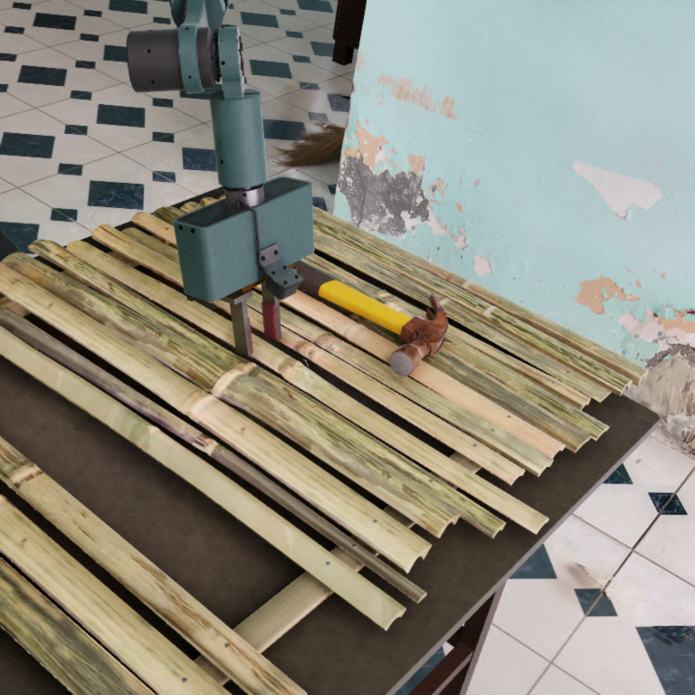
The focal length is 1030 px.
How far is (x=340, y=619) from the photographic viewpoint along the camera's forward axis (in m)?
0.820

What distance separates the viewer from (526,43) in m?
1.782

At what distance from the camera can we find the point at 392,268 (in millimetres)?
1221

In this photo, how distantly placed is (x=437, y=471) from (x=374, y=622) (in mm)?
190

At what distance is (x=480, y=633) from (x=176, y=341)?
538mm

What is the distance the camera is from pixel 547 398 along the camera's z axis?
1.061 m

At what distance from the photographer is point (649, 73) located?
5.500ft

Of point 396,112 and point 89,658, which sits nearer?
point 89,658

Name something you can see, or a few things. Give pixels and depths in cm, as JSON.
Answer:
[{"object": "bamboo slat", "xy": [532, 516], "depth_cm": 91.5}, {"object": "split bamboo", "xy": [144, 327], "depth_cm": 104.1}, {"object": "brown straw broom", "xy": [318, 143], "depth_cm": 269.4}]

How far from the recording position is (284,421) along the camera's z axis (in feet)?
3.154

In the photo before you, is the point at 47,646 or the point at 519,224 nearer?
the point at 47,646

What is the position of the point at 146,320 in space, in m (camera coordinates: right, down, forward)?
(-0.205, -0.027, 1.053)

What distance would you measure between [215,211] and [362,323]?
23.5 centimetres

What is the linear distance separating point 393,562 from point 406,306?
1.291 feet

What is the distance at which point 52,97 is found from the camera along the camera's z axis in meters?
2.694

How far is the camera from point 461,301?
46.54 inches

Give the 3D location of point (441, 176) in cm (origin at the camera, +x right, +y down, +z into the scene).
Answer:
(18.1, -32.9, 199.4)
